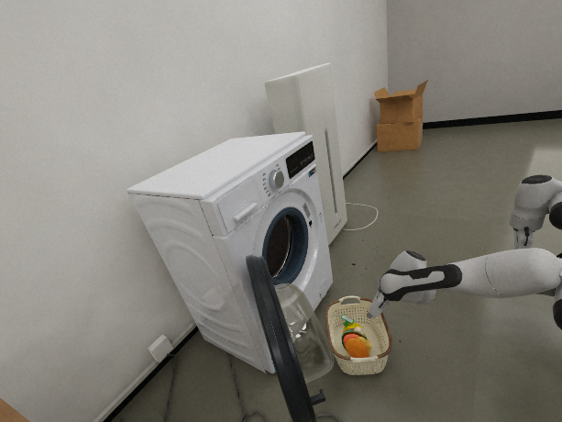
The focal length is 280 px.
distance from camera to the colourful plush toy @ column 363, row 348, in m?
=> The colourful plush toy @ column 363, row 348 has a depth from the camera of 1.080 meters.
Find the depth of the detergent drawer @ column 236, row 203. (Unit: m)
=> The detergent drawer @ column 236, row 203 appears at a camera distance of 0.825 meters.
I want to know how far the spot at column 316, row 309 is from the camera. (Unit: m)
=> The camera sees the spot at column 316, row 309 at a depth of 1.416 meters.
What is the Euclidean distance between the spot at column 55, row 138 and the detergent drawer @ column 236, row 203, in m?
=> As the crow flies, the spot at column 55, row 138 to the detergent drawer @ column 236, row 203 is 0.648 meters.
